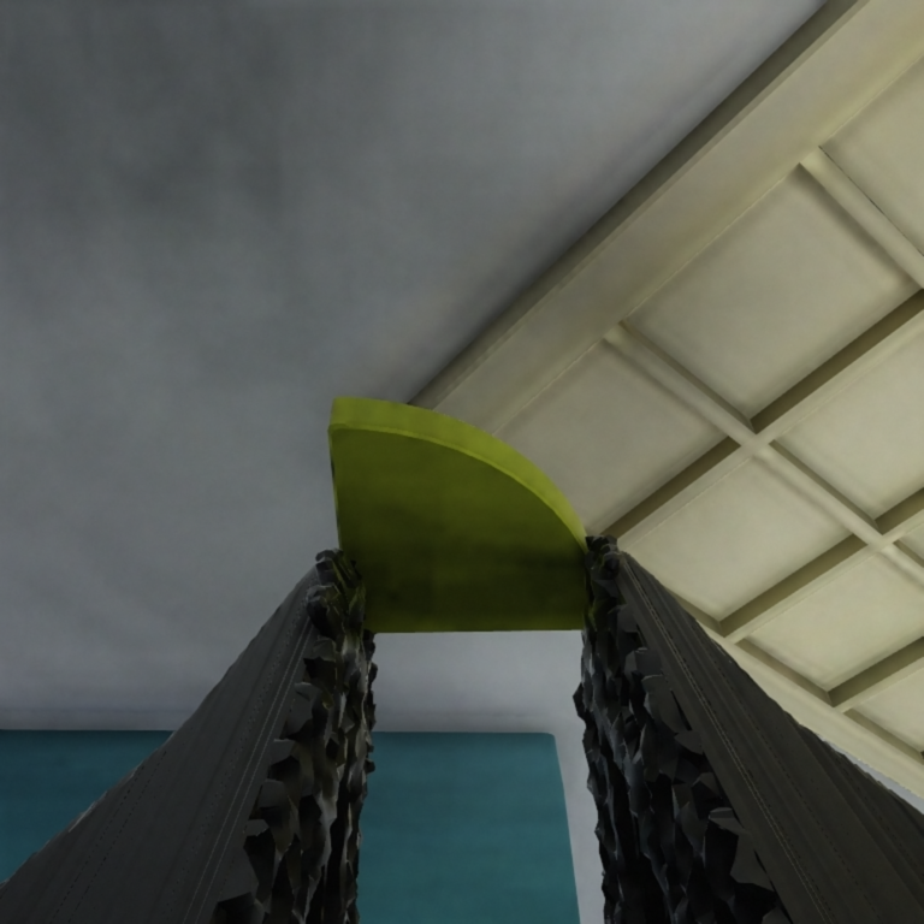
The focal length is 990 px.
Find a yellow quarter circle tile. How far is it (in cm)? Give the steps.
Location: (422, 546)
Edge pixels: (335, 515), (574, 512)
Size in the image = sqrt((574 - 335)**2 + (515 - 512)**2) = 239 px
Real size ~ 2.3 cm
Distance = focal length * real size / size in the image = 990 * 2.3 / 239 = 9.5 cm
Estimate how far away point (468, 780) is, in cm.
17.5
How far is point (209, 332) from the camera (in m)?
0.127
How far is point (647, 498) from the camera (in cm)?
14.4
